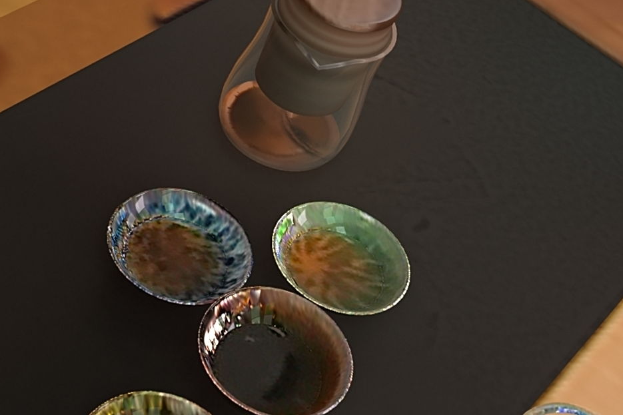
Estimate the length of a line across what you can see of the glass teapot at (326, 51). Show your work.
True span: about 7.5 cm
Edge pixels: (265, 18), (373, 77)
Span in pixels = sqrt((373 - 265)^2 + (77 - 18)^2) = 123 px
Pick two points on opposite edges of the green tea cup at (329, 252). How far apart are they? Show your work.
True span: about 8.5 cm
Edge pixels: (278, 221), (402, 297)
Span in pixels = sqrt((402 - 278)^2 + (297 - 221)^2) = 145 px
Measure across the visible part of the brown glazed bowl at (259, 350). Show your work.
True span: about 8.3 cm
Edge pixels: (199, 350), (350, 350)
Span in pixels = 350 - 199 = 151 px
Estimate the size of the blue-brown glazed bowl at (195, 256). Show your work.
True span: about 8.5 cm
Edge pixels: (108, 223), (251, 271)
Span in pixels = sqrt((251 - 108)^2 + (271 - 223)^2) = 151 px
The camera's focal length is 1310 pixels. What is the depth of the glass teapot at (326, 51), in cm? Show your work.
Depth = focal length * true span / span in pixels = 1310 * 7.5 / 123 = 79.9 cm
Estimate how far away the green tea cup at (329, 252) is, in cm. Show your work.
Depth = focal length * true span / span in pixels = 1310 * 8.5 / 145 = 76.8 cm
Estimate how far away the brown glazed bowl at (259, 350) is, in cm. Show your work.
Depth = focal length * true span / span in pixels = 1310 * 8.3 / 151 = 72.0 cm
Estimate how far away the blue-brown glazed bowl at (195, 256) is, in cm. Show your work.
Depth = focal length * true span / span in pixels = 1310 * 8.5 / 151 = 73.7 cm
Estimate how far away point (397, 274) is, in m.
0.78
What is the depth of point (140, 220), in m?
0.76
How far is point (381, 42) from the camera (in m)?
0.79
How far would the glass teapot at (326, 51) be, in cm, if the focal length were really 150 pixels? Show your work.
Depth = focal length * true span / span in pixels = 150 * 7.5 / 123 = 9.1 cm
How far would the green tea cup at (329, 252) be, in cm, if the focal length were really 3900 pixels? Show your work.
Depth = focal length * true span / span in pixels = 3900 * 8.5 / 145 = 228.6 cm
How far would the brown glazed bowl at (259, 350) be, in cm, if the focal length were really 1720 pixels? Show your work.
Depth = focal length * true span / span in pixels = 1720 * 8.3 / 151 = 94.5 cm
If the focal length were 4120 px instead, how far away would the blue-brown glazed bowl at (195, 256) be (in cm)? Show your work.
Depth = focal length * true span / span in pixels = 4120 * 8.5 / 151 = 231.9 cm
